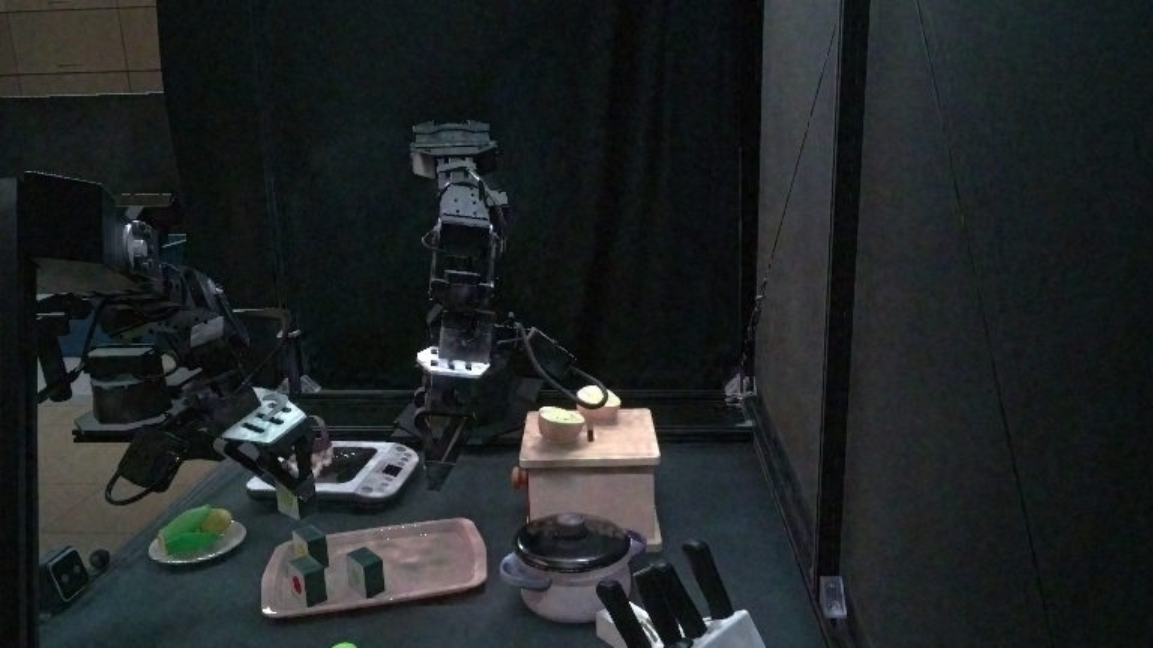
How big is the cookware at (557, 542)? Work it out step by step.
True size: about 11.2 cm
Opposite edges: (512, 542), (630, 542)
Apparent size = 630 - 512 = 118 px
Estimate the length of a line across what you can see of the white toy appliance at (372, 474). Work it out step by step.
True size: about 10.4 cm
Opposite edges: (329, 474), (413, 474)
Apparent size = 413 - 329 = 84 px
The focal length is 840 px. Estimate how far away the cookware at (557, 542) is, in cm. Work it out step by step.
Distance from the camera = focal length * true size / apparent size = 840 * 11.2 / 118 = 79.7 cm
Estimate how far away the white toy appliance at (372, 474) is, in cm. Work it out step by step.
Distance from the camera = focal length * true size / apparent size = 840 * 10.4 / 84 = 104.0 cm
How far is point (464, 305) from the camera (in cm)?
74.0
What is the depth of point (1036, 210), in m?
0.393
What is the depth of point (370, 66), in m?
1.291
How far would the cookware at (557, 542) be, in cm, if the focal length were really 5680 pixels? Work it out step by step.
Distance from the camera = focal length * true size / apparent size = 5680 * 11.2 / 118 = 539.1 cm
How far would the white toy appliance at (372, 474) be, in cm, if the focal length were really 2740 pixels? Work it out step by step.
Distance from the camera = focal length * true size / apparent size = 2740 * 10.4 / 84 = 339.2 cm
